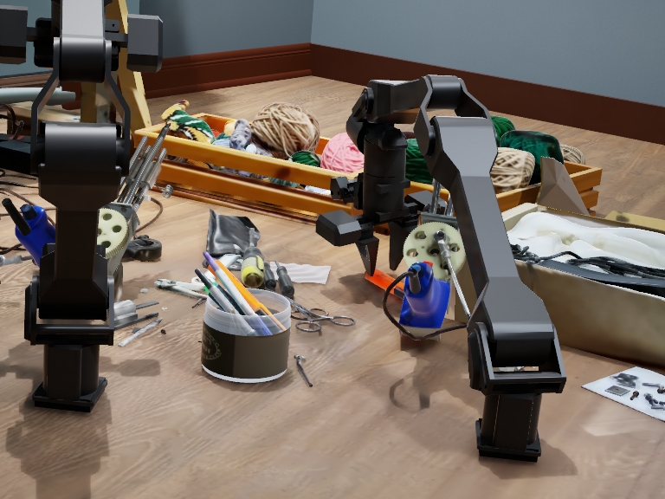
Operator: distance the grey metallic block seen at [123, 319] and point [546, 255]
Give it in feet. Roughly is fine. Number only.
Robot: 2
Operator: Work out how far point [122, 154] is from point [422, 377]. Give it in feet. Roughly is fine. Number only.
Robot: 2
Operator: So is the steel pliers seen at [179, 288] further from the camera than 9 feet, would you say? True or false?
Robot: false
Operator: Check which of point [603, 481] and the grey metallic block seen at [123, 319] is farther from the camera.
Robot: grey metallic block seen at [123, 319]
Operator: How far is the steel pliers seen at [179, 288] to point [548, 21] (feet)? Roughly is fine. Number only.
Robot: 6
Operator: how far is point [603, 481] from point [114, 243] in real life
Give it in feet. Roughly is fine. Number only.
Robot: 2
Operator: What's the z-distance of point [422, 377] from the camera (feet)? Roughly is fine. Number only.
Robot: 5
Operator: What distance is point [114, 243] from the camera at (feet)? Roughly is fine. Number only.
Robot: 5
